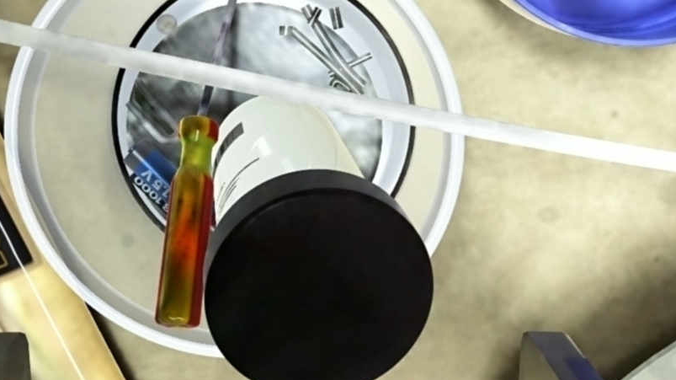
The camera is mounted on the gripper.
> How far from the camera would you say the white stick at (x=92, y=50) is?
The distance from the camera to the white stick at (x=92, y=50) is 209mm.
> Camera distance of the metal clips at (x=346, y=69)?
The camera sees the metal clips at (x=346, y=69) at a depth of 267mm.
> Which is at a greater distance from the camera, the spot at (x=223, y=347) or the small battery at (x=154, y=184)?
Checking the spot at (x=223, y=347) against the small battery at (x=154, y=184), the farther from the camera turns out to be the small battery at (x=154, y=184).
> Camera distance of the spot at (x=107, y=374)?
The camera is separated from the spot at (x=107, y=374) by 277mm.
